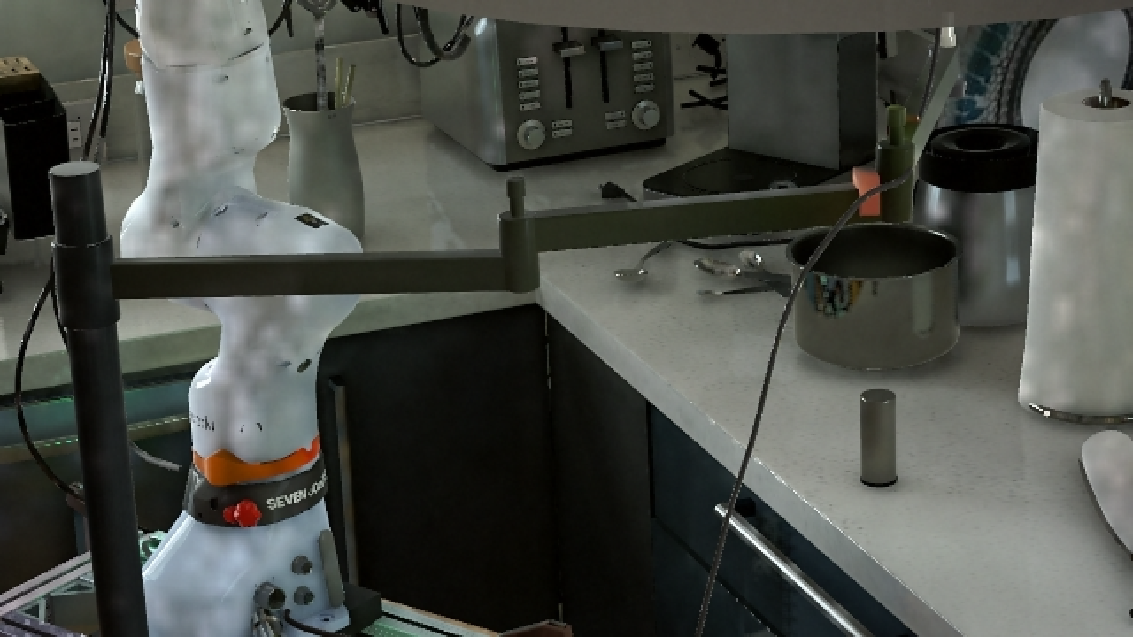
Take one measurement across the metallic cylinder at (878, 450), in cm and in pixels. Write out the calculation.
Actual size ≈ 8.6 cm
Edges: (878, 389), (878, 486)
Size in the image = 486 − 389 = 97 px
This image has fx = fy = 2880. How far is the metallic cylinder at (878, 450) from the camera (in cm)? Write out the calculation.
Depth = focal length × actual size ÷ size in the image = 2880 × 8.6 ÷ 97 = 255.3 cm
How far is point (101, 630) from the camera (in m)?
2.064
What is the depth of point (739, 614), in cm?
276.2
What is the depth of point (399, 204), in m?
3.357
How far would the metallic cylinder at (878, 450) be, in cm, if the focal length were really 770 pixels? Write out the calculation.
Depth = focal length × actual size ÷ size in the image = 770 × 8.6 ÷ 97 = 68.3 cm
